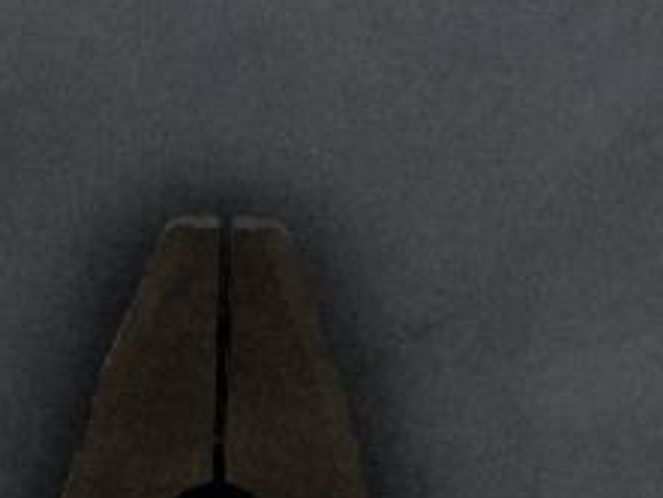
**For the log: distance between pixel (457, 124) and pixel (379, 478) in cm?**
2.6

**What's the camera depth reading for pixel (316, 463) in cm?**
9.8

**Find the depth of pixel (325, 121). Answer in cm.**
10.7

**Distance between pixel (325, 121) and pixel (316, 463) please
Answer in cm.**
2.4

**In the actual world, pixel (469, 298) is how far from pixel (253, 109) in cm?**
2.0

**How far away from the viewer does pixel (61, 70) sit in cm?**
10.5

